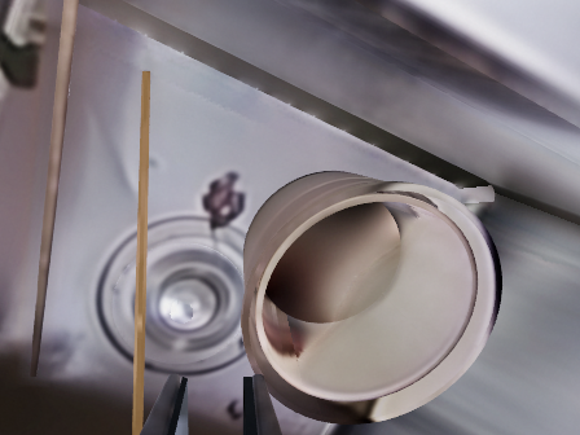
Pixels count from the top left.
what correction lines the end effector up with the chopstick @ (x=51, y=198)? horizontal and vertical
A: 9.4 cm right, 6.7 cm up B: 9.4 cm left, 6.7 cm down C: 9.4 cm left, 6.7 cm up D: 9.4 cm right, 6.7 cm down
C
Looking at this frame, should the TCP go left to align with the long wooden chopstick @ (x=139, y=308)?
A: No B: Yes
B
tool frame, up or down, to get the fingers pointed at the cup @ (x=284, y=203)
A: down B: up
B
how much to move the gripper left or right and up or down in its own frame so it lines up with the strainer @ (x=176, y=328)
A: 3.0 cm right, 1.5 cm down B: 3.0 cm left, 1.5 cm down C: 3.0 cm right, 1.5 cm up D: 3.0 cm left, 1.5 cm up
B
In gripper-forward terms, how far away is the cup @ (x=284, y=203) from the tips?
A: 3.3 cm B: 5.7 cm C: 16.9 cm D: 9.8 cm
D
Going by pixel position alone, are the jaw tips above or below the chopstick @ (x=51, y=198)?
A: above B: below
B
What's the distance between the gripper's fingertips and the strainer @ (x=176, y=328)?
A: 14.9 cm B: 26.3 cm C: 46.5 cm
A
